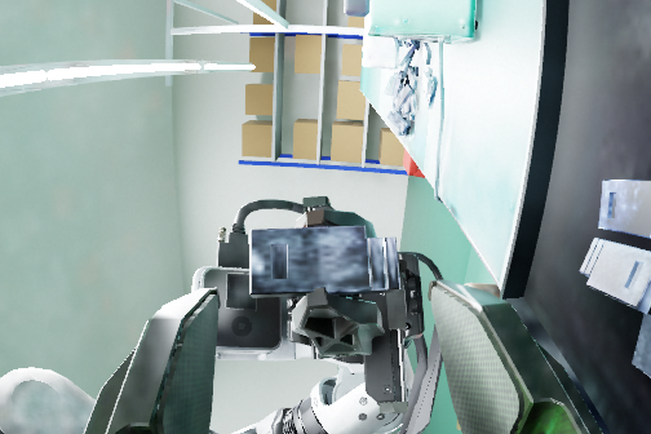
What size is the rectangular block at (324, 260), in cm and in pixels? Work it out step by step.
Actual span: about 4.1 cm
Edge pixels: (249, 263), (397, 258)
Span in the image = sqrt((397 - 249)^2 + (263 - 258)^2) = 148 px
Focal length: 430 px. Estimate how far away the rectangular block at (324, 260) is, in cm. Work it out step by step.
Distance = focal length * actual span / span in the image = 430 * 4.1 / 148 = 11.9 cm
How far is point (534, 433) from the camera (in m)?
0.060
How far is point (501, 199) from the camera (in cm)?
27.6
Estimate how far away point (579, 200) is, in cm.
16.6
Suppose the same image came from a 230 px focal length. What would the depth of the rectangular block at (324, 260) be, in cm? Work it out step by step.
Distance = focal length * actual span / span in the image = 230 * 4.1 / 148 = 6.4 cm
